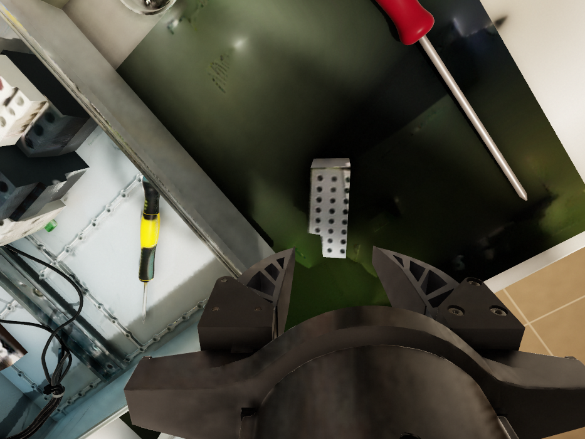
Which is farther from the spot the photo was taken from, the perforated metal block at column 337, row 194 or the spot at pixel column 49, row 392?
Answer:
the spot at pixel column 49, row 392
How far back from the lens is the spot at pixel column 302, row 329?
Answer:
9.6 centimeters
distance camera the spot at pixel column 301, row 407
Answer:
7.7 centimeters
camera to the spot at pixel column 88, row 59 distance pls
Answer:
23.6 centimeters
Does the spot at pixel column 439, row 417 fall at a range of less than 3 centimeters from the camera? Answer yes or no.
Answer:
no
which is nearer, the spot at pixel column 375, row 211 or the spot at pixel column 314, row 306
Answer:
the spot at pixel column 375, row 211
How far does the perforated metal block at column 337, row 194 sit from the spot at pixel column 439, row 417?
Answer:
19.1 centimeters
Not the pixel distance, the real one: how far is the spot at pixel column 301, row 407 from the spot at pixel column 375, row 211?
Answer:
22.6 centimeters
